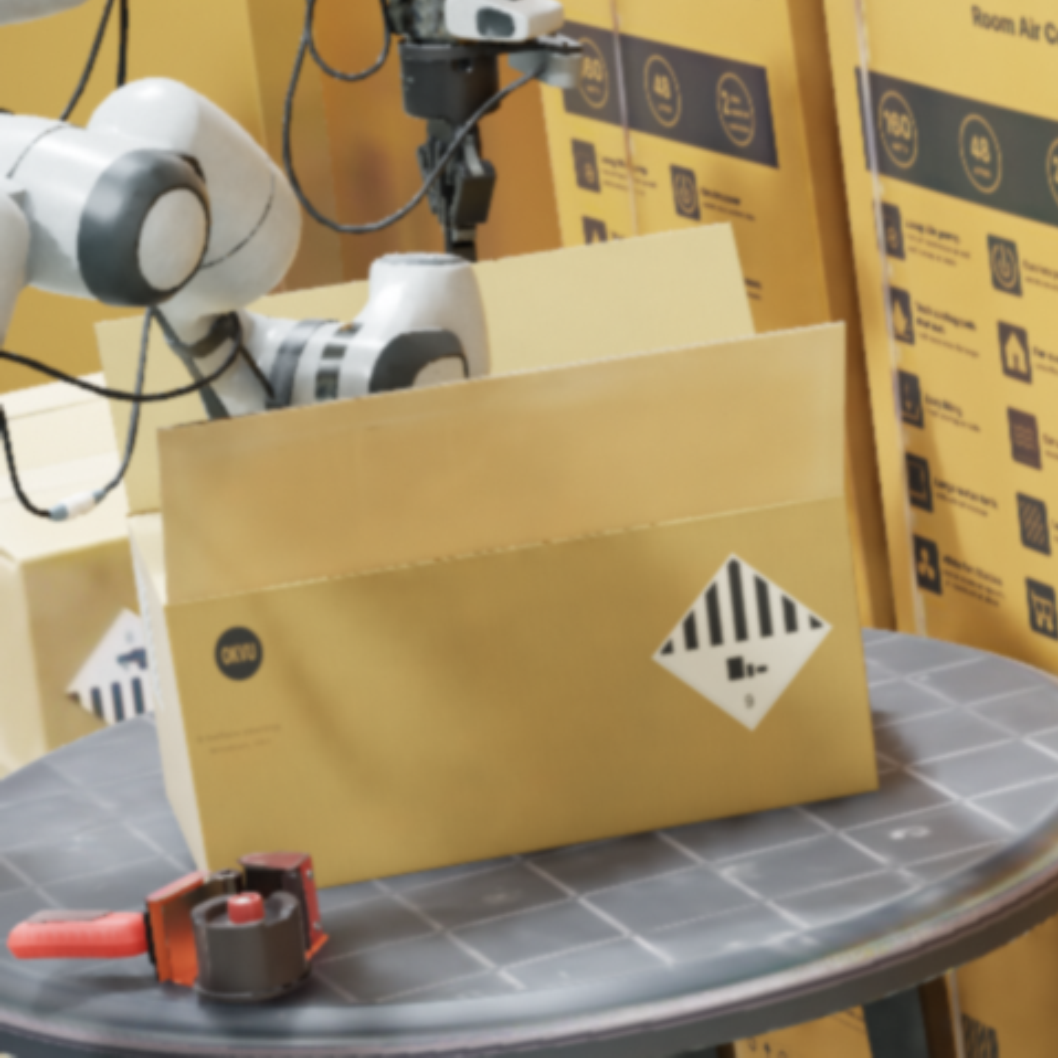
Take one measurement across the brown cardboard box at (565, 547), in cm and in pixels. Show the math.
Actual size ≈ 51.2 cm
Edges: (141, 618), (845, 501)
Size in the image = √((845 − 141)² + (618 − 501)²) = 714 px
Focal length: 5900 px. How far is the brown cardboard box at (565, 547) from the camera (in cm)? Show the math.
Distance from the camera = focal length × actual size ÷ size in the image = 5900 × 51.2 ÷ 714 = 423.1 cm
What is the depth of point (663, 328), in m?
4.517
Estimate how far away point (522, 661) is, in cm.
423.1
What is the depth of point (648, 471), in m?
4.208
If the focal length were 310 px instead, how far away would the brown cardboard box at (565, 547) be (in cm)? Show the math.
Distance from the camera = focal length × actual size ÷ size in the image = 310 × 51.2 ÷ 714 = 22.2 cm
